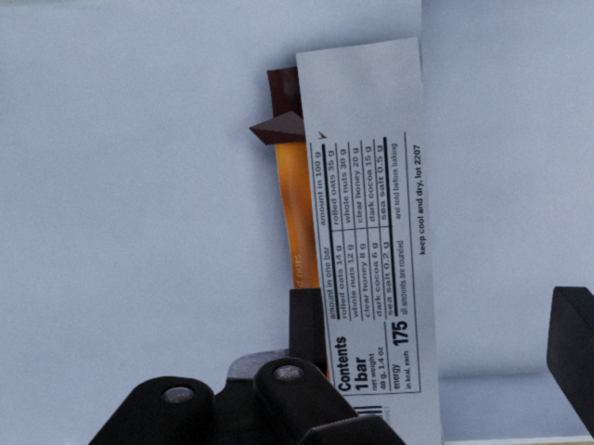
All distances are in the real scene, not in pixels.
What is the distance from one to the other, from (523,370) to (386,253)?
120 mm

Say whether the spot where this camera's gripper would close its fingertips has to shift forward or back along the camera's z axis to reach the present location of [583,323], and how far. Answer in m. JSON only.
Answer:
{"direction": "back", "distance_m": 0.025}

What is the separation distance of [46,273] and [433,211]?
13.6 cm

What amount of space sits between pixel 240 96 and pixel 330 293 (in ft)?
0.201

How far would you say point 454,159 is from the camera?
250mm

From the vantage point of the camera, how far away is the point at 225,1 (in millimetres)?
188

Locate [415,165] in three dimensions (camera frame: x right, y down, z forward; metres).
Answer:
(0.031, -0.015, 0.182)

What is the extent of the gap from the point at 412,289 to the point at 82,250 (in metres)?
0.101

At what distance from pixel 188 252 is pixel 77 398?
0.067m

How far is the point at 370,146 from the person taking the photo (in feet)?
0.596

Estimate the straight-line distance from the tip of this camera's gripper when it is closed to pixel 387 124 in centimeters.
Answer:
5.1

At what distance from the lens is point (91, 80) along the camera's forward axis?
0.645 feet

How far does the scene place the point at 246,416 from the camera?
117 mm

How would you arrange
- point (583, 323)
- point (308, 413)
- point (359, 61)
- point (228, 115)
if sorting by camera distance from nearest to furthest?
point (308, 413)
point (583, 323)
point (359, 61)
point (228, 115)

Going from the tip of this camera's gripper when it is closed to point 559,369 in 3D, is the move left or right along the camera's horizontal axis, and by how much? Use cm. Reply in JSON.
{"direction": "right", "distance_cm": 2.7}

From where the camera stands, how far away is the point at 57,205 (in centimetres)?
21.0

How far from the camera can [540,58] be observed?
0.777ft

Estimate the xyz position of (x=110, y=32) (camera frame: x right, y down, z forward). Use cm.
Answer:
(-5.1, -5.2, 19.2)

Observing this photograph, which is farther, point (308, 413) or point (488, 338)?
point (488, 338)

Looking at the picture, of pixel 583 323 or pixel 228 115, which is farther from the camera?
pixel 228 115

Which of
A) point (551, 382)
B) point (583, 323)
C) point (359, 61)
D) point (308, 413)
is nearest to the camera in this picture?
point (308, 413)

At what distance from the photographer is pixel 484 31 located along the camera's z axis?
0.769ft

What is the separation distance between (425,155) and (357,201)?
0.022 meters

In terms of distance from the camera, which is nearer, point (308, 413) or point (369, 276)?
point (308, 413)

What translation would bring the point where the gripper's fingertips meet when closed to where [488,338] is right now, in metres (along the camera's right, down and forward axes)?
(0.043, 0.023, 0.105)

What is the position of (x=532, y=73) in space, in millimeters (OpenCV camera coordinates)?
(81, -51, 238)

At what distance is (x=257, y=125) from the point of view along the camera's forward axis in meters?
0.187
